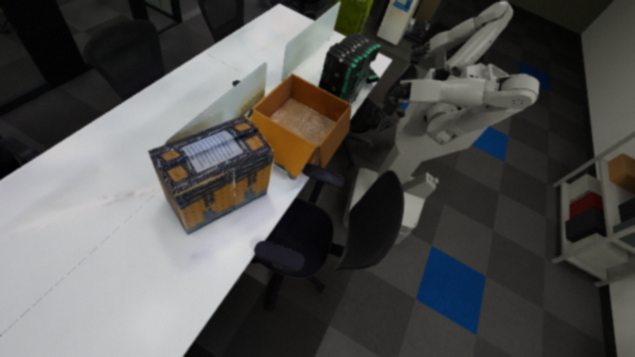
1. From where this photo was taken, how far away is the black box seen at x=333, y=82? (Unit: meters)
1.98
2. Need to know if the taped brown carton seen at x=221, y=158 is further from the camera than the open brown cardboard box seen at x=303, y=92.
no
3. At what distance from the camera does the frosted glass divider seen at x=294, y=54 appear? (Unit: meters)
2.21
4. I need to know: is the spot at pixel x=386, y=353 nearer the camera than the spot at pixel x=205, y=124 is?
no
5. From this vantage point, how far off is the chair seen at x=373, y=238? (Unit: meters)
1.49
